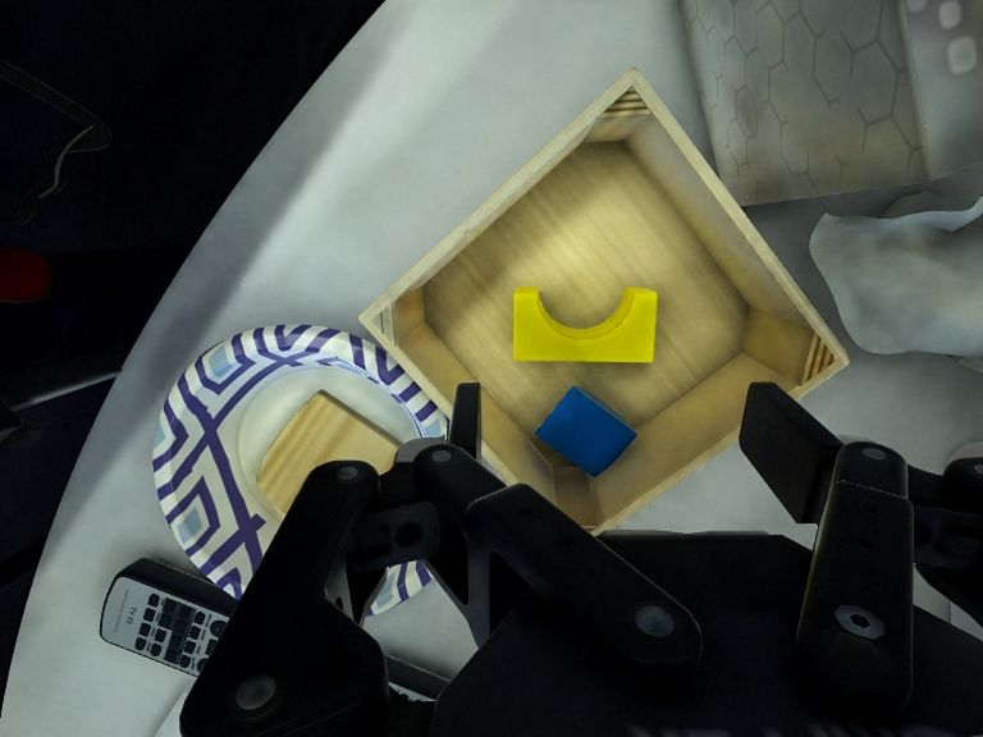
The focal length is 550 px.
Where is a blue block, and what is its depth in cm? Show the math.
Position in the image: (572, 426)
Edge pixels: (555, 407), (618, 457)
Apparent size = √((618 - 555)² + (457 - 407)²) = 80 px
True size ≈ 3.8 cm
Depth = focal length · true size / apparent size = 550 · 3.8 / 80 = 26.1 cm
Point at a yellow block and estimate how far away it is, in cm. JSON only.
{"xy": [530, 317], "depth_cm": 23.6}
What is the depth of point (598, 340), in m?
0.236
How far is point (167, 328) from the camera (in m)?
0.284
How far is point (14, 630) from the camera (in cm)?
128.5
